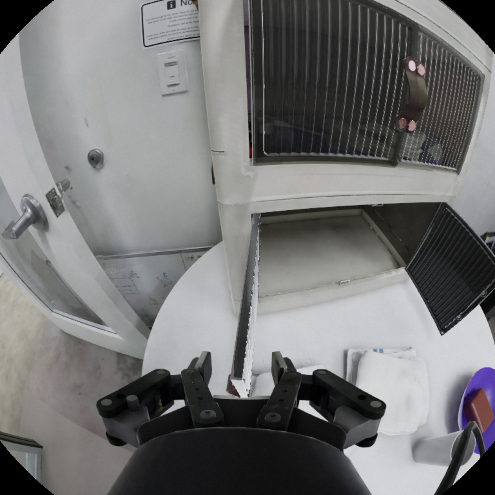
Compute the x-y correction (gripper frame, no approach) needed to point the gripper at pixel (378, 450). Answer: 23.0cm right / 25.2cm down
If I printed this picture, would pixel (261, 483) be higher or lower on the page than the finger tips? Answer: Lower
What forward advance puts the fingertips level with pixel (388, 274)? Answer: About 25.9cm
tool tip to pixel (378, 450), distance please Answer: About 34.7cm
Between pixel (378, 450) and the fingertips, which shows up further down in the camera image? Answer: Pixel (378, 450)
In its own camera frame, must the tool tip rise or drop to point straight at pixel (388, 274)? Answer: Up
